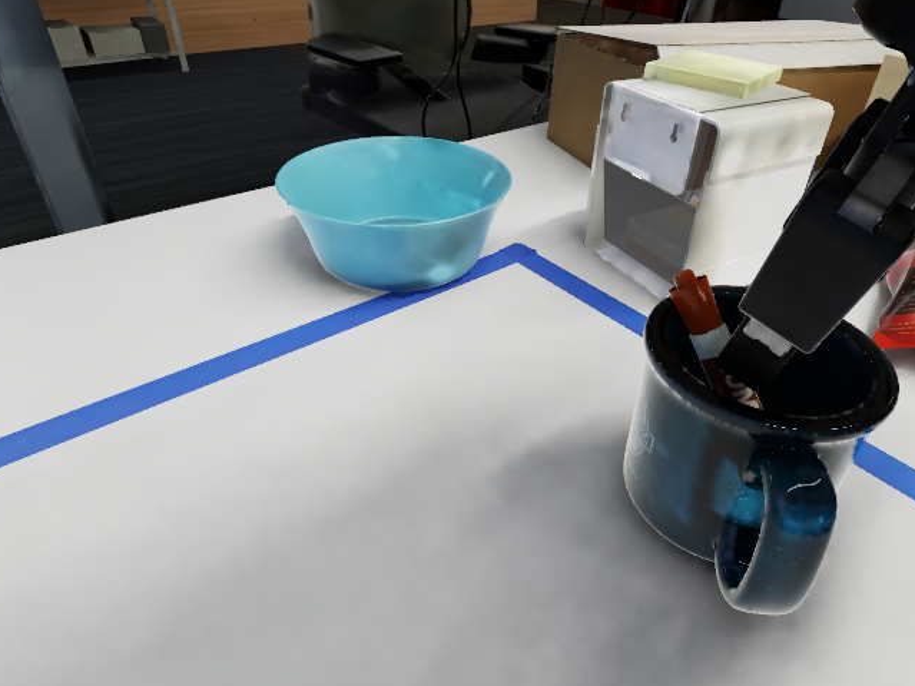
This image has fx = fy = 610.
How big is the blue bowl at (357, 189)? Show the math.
Actual span ≈ 13.8 cm
Edge pixels: (295, 214), (495, 214)
Apparent span = 495 - 295 = 200 px
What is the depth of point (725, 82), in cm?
41.8
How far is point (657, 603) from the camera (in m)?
0.263
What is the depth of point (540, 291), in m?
0.467
